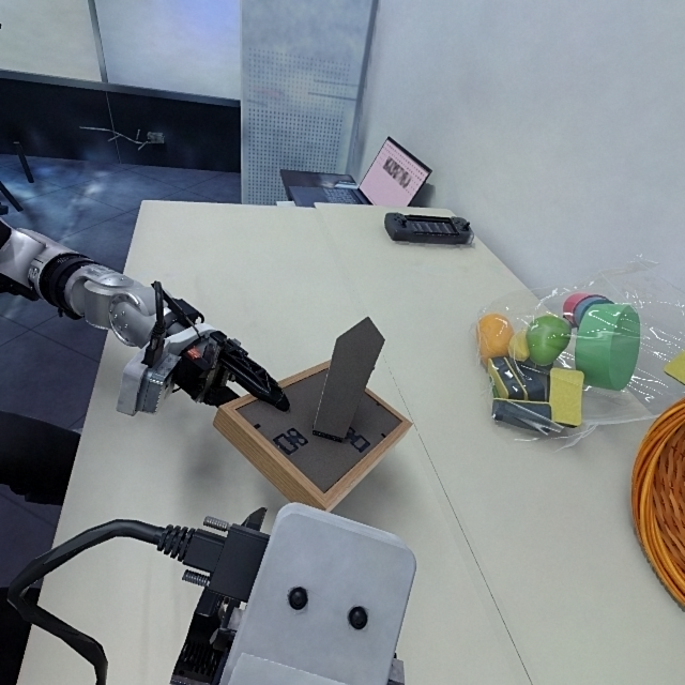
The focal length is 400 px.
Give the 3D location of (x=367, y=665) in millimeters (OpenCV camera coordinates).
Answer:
(8, 100, 122)

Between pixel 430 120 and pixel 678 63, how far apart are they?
780mm

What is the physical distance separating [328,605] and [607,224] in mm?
801

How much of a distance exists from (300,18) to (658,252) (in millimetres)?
1664

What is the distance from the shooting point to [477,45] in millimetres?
1027

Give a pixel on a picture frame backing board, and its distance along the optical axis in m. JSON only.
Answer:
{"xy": [345, 413], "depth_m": 0.357}

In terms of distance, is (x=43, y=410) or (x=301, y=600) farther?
(x=43, y=410)

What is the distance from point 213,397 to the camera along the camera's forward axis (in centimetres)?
38.3

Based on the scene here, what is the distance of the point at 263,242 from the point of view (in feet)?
2.768

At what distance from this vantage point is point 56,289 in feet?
1.378

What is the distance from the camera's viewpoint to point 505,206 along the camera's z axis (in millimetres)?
950

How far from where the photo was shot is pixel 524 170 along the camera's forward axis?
88.5 centimetres

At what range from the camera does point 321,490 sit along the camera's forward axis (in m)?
0.300

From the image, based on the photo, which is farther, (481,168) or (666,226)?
(481,168)

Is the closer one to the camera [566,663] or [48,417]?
[566,663]

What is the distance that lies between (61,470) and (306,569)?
60.0 cm

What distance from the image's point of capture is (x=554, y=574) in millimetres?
416

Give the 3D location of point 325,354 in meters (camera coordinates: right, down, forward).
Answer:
(-0.026, 0.019, 0.612)

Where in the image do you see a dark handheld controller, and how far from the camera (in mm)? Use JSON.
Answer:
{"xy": [451, 227], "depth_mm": 988}
